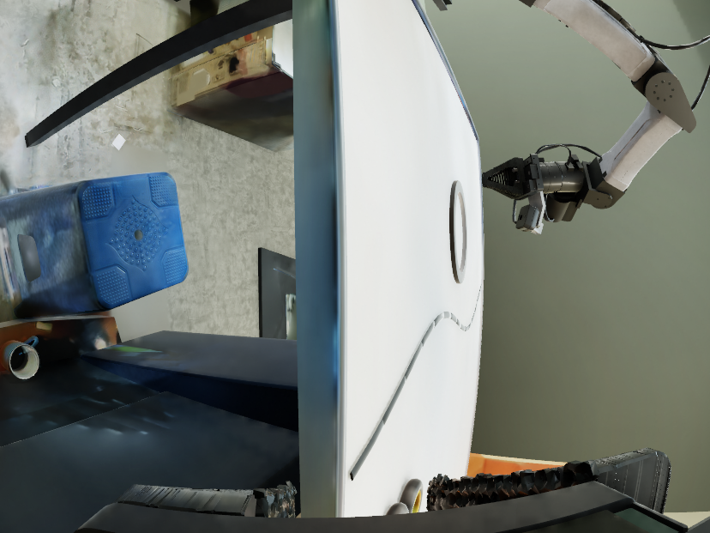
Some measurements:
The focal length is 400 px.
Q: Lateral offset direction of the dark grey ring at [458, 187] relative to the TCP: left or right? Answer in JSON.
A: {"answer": "right"}
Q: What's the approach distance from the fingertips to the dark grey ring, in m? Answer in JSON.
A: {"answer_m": 0.206}
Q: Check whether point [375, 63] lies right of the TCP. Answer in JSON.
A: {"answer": true}
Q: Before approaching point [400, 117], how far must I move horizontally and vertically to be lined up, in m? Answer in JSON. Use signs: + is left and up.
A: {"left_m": -0.031, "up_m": 0.166}
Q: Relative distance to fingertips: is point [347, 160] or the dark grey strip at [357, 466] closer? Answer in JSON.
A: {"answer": "dark grey strip at [357, 466]"}
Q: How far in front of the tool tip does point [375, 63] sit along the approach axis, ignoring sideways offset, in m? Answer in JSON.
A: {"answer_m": 0.026}
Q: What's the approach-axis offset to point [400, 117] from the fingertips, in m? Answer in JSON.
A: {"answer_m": 0.059}
